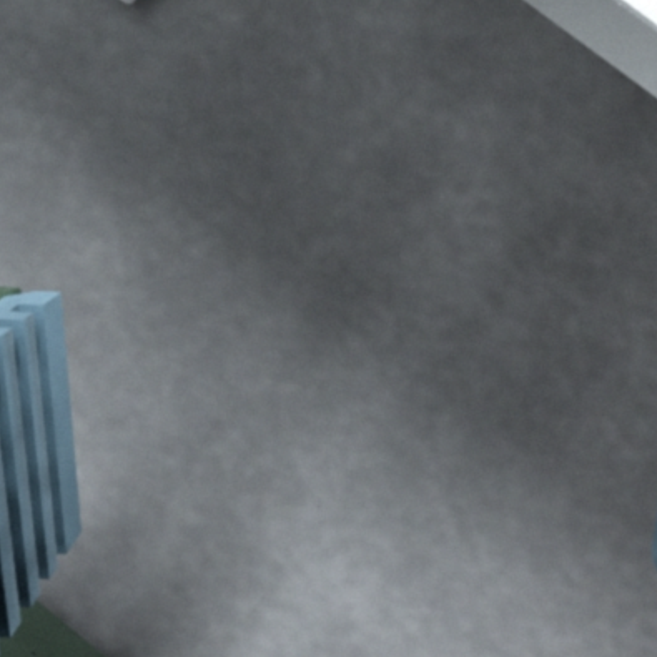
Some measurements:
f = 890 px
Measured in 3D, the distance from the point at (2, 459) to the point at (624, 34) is 12.7 cm.
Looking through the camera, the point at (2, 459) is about 7.2 cm away.
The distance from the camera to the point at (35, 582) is 7.7 cm.
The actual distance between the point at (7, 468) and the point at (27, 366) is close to 0.8 cm.
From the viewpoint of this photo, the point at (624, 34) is 15.2 cm away.
